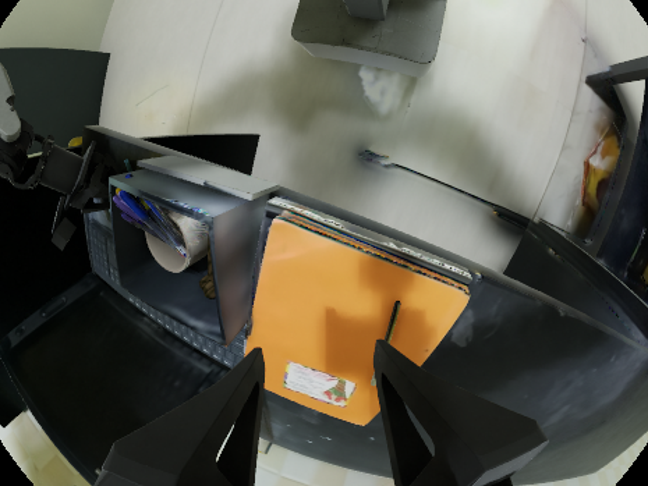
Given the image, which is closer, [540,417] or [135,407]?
[135,407]

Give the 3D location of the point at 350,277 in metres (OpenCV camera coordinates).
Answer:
(0.024, 0.031, 0.236)

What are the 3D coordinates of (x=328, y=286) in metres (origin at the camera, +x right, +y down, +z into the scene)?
(0.004, 0.040, 0.246)

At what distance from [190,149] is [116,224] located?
58.6cm

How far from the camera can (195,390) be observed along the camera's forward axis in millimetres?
365

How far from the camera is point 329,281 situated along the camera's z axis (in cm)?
24.4

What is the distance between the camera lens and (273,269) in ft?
0.838

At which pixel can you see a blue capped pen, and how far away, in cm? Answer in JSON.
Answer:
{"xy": [142, 217], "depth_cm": 25.8}

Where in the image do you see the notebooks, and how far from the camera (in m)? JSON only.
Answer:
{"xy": [400, 248], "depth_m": 0.231}

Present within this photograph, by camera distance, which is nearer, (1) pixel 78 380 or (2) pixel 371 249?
(2) pixel 371 249

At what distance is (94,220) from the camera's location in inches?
16.79

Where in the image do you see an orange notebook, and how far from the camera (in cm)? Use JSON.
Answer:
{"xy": [321, 316], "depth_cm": 26.1}

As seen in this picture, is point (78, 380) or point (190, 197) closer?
point (190, 197)

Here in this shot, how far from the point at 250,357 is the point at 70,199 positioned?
0.374 meters

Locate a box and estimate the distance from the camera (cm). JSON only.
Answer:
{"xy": [187, 194], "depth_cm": 22.8}

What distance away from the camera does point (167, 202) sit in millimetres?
205

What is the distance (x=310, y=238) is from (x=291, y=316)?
0.093 metres

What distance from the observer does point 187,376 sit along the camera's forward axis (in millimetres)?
382

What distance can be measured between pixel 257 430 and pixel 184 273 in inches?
12.82

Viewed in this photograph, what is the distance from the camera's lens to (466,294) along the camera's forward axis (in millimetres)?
213

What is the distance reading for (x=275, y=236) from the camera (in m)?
0.241
